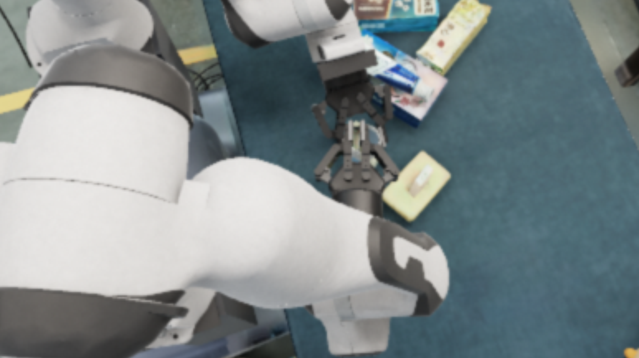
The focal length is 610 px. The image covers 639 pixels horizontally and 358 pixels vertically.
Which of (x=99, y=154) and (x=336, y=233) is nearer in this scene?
(x=99, y=154)

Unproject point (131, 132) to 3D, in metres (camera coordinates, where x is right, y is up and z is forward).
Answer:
(-0.117, 0.030, 0.404)

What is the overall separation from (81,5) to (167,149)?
2.308ft

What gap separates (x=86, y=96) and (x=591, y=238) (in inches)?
36.59

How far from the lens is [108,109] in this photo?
403mm

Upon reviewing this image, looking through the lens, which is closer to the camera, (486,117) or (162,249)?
(162,249)

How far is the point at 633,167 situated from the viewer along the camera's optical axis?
1094 millimetres

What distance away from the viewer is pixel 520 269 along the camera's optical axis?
105.2 centimetres

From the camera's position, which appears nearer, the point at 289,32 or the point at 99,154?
the point at 99,154

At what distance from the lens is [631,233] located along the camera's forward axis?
3.483 ft

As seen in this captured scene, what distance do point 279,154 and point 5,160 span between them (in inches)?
26.86

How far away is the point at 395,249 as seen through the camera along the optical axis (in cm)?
58.6

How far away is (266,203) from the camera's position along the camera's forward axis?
42.8cm

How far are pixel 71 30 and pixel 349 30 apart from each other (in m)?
0.482

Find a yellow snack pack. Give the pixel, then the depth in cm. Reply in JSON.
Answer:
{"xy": [436, 51], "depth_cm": 111.5}

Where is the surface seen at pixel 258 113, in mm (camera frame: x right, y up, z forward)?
(-109, 123, 1146)

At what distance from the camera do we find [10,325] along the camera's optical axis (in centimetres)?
37.1

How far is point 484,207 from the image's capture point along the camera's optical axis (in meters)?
1.084
